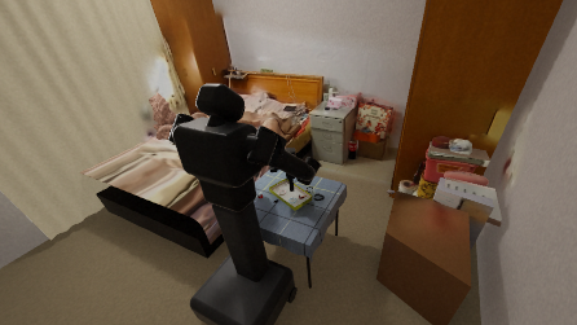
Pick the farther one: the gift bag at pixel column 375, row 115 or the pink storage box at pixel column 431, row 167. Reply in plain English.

That's the gift bag.

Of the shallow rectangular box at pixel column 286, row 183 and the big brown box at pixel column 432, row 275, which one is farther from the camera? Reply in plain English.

The shallow rectangular box lies farther out.

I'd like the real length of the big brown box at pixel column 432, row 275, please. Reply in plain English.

Estimated 0.69 m.

